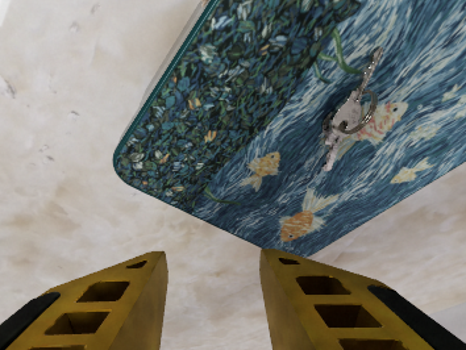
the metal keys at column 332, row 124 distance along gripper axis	1.9cm
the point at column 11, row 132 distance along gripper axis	10.3cm
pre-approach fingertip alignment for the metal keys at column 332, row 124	4.3cm right / 4.6cm up
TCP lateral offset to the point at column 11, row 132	14.0cm left
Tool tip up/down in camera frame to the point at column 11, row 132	up
